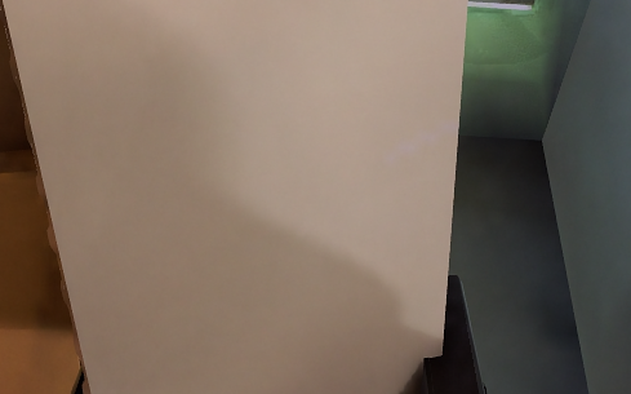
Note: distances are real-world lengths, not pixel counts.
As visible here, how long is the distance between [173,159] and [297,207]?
0.014m

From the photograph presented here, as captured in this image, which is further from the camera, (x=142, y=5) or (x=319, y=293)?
(x=319, y=293)

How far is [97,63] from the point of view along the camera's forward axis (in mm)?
71

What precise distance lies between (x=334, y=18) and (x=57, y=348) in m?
0.427

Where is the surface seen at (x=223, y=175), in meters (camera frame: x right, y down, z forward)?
(-0.009, -0.002, 0.080)

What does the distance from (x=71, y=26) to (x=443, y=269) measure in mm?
48

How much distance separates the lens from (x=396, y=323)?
0.311 feet

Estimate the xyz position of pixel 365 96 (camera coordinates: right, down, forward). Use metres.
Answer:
(0.005, -0.010, 0.079)

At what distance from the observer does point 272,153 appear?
80mm

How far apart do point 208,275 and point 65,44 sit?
0.093 ft

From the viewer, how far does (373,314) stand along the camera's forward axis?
93 mm

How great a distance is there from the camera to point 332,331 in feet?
0.306

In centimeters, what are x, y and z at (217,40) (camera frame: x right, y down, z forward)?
(-0.9, -1.4, 7.3)

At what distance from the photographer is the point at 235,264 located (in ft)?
0.280

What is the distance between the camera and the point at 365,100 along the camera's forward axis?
0.079m

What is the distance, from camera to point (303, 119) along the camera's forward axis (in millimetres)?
78

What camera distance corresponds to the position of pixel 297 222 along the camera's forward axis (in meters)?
0.084
